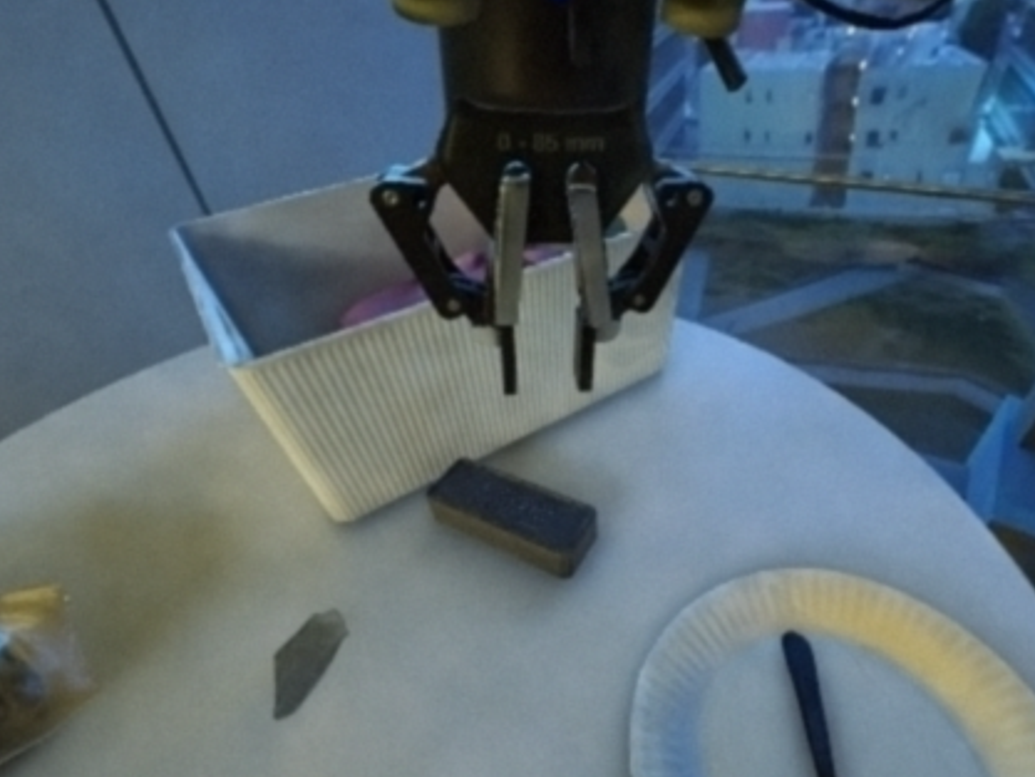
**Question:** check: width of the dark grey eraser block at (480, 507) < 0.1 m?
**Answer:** Yes.

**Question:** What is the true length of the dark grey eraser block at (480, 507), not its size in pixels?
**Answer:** 0.130 m.

